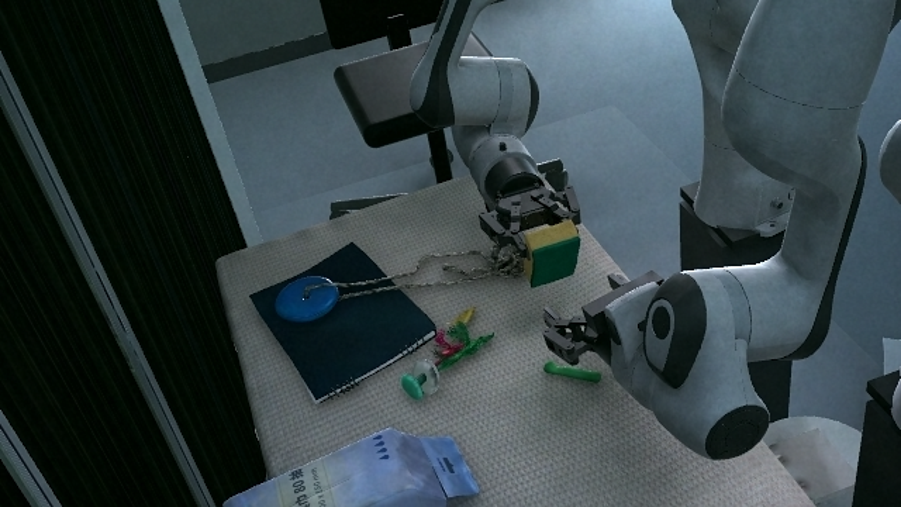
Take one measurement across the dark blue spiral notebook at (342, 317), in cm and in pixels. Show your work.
Real size ~ 19.2 cm
Opposite edges: (284, 351), (389, 290)
Apparent size = sqrt((389 - 284)**2 + (351 - 290)**2) = 121 px
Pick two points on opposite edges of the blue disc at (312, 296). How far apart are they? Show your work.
Real size ~ 10.0 cm
Opposite edges: (277, 314), (334, 286)
Apparent size = sqrt((334 - 277)**2 + (314 - 286)**2) = 64 px
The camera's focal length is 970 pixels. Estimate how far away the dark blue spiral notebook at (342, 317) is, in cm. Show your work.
Distance from the camera = focal length * real size / apparent size = 970 * 19.2 / 121 = 153.9 cm
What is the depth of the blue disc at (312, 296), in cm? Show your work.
Distance from the camera = focal length * real size / apparent size = 970 * 10.0 / 64 = 151.6 cm
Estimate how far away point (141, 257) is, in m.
1.723
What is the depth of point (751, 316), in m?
0.915
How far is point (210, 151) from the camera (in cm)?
223.3
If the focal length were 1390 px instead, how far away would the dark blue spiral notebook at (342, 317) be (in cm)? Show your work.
Distance from the camera = focal length * real size / apparent size = 1390 * 19.2 / 121 = 220.6 cm
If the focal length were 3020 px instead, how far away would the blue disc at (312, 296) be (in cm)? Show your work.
Distance from the camera = focal length * real size / apparent size = 3020 * 10.0 / 64 = 471.9 cm
